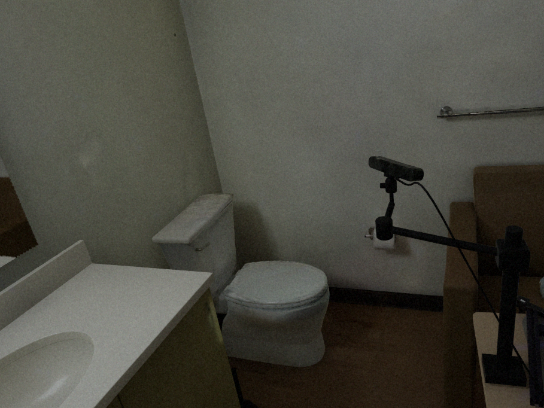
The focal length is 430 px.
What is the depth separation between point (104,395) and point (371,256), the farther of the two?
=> 1.36 metres
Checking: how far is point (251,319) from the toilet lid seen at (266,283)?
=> 0.18 metres
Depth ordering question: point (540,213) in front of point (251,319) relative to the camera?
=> Yes
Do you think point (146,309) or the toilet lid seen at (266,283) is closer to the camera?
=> Point (146,309)
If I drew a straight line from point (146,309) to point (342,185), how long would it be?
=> 1.28 metres
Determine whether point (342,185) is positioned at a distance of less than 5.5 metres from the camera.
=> Yes
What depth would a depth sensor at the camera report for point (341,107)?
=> 2.08 metres
